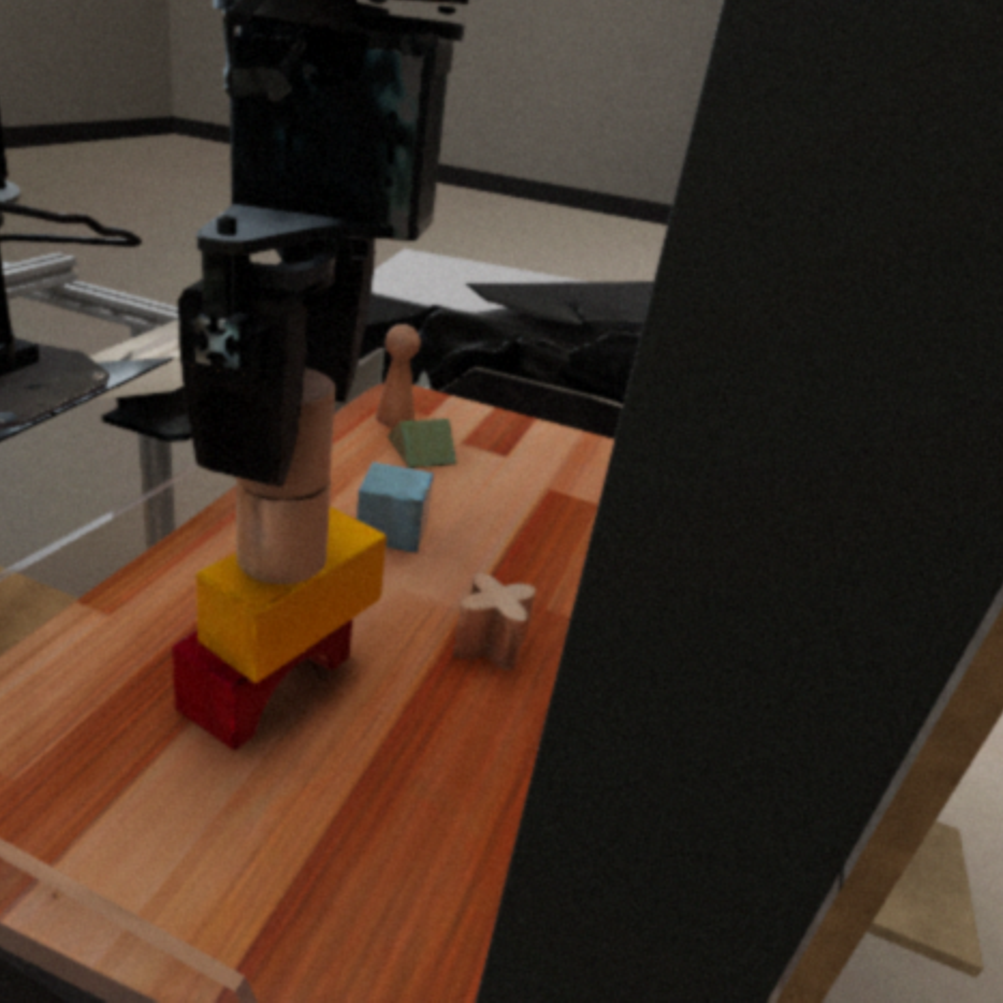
[INFO] the wooden cross-shaped block near [507, 608] width, estimated (centimetres): 3
[INFO] the green block near [409, 439]–the wooden cylinder near [291, 546] distance (centimetres): 21
